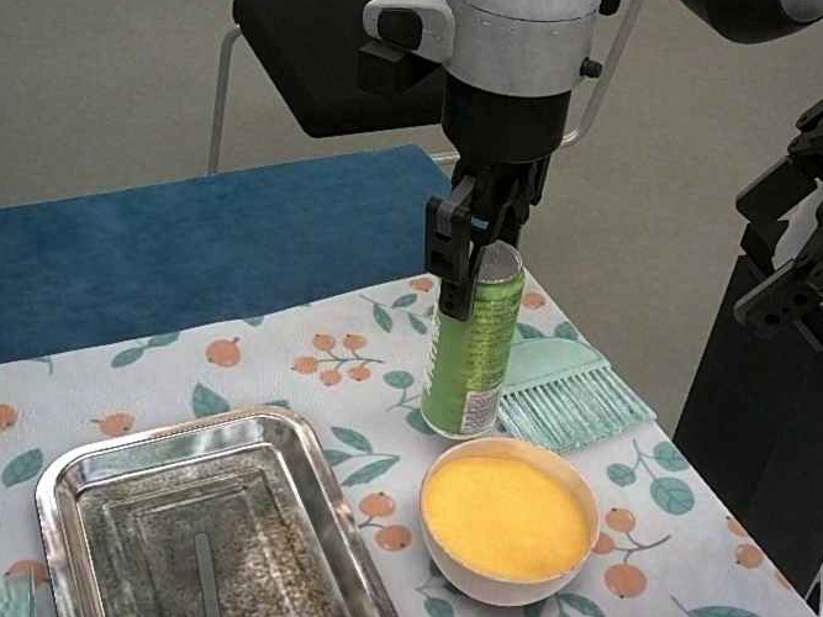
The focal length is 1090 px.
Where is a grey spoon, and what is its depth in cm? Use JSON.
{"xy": [207, 574], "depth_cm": 68.3}
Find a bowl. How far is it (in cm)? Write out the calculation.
Location: (516, 515)
Endpoints: (441, 454), (568, 581)
Size in pixels = √((568 - 441)² + (581 - 454)²) = 180 px
Actual size ≈ 12.0 cm
Distance from the camera = focal length · actual size / size in pixels = 1090 · 12.0 / 180 = 72.7 cm
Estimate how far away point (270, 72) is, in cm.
178.4
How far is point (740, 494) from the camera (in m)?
1.097
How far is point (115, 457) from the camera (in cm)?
73.8
